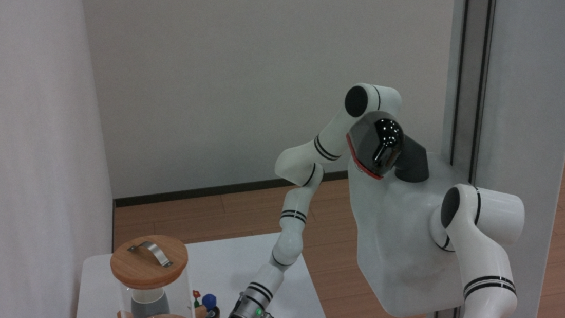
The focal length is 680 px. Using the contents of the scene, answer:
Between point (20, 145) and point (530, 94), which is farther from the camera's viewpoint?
point (20, 145)

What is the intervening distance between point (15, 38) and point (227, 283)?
800 millimetres

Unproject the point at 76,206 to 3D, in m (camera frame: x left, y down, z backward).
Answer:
(0.630, 0.145, -2.083)

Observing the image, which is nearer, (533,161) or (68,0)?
(533,161)

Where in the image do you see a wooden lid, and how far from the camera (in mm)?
(145,254), 1363 mm

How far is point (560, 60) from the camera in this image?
1.117 m

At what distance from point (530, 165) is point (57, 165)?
3.921 ft

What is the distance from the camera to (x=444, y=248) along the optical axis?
1119 mm

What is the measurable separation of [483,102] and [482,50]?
0.297 feet

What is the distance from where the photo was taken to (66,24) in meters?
2.356

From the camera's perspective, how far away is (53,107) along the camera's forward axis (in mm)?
1847

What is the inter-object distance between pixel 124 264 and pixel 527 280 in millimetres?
794

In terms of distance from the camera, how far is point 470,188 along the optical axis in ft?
3.376

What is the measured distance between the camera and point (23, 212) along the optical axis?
1303 mm

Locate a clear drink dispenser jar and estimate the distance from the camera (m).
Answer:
[156,316], 1.335 m

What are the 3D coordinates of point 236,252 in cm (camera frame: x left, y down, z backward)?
(12.9, 26.4, -191.3)

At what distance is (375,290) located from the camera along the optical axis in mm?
1327

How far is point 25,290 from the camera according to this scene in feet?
4.097
